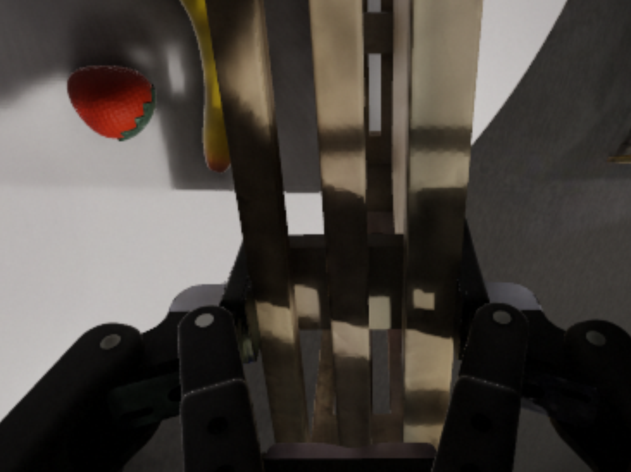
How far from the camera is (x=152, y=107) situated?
1.032 feet

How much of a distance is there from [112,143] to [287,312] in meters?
0.260

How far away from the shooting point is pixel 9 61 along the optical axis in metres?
0.301

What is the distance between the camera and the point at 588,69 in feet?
5.232

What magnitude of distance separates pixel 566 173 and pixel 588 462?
1975 millimetres

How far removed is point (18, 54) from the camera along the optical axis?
300mm

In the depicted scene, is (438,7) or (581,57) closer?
(438,7)

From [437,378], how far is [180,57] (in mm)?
273

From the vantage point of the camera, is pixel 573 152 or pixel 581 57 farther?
pixel 573 152

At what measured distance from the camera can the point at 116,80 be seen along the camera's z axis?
29.9 centimetres

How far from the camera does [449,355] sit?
0.146m

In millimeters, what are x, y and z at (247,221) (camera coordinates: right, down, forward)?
(-15, -5, 124)

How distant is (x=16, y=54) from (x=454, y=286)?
11.52 inches

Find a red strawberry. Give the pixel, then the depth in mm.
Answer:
[114, 97], 298 mm

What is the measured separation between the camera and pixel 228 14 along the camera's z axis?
0.093 metres

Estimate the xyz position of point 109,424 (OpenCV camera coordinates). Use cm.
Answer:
(-4.4, 3.8, 12.7)

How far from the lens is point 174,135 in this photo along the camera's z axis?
36.5 centimetres

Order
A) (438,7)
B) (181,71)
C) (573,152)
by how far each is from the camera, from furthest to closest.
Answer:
(573,152) > (181,71) > (438,7)
